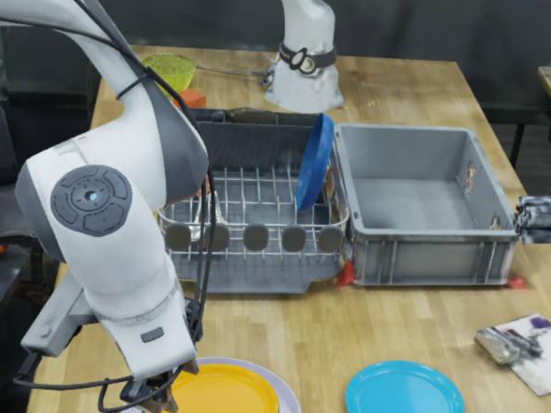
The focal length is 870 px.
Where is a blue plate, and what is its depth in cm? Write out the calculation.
Position in the image: (423, 395)
Edges: (345, 403), (463, 403)
Size in the image = 463 - 345 = 118 px
Real size: about 17.7 cm
Depth = focal length * real size / size in the image = 870 * 17.7 / 118 = 130.5 cm
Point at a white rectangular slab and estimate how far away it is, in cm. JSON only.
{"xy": [541, 352], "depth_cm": 143.7}
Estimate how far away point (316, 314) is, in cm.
145.0
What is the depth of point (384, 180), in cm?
182.6
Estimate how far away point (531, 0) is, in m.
2.44
